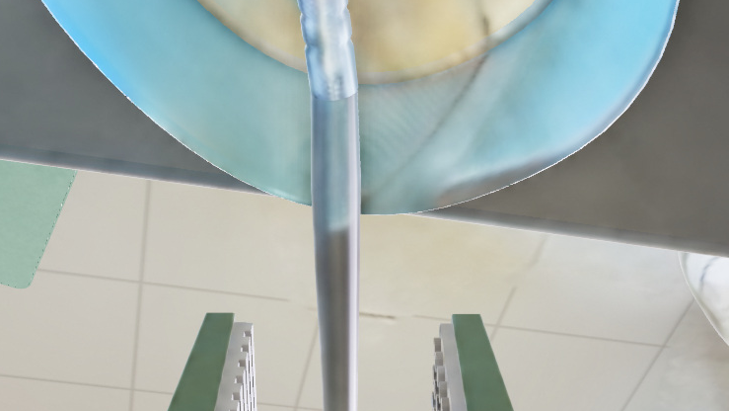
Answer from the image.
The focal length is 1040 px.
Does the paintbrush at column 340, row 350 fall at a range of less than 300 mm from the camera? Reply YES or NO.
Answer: YES
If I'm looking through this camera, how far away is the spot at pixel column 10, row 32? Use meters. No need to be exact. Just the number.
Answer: 0.19
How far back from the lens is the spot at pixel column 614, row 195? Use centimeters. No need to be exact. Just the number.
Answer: 22
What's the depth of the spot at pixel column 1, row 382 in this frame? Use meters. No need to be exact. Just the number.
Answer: 1.57
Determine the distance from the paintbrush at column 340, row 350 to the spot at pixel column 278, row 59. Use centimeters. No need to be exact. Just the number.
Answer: 5
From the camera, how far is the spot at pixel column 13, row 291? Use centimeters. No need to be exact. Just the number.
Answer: 142
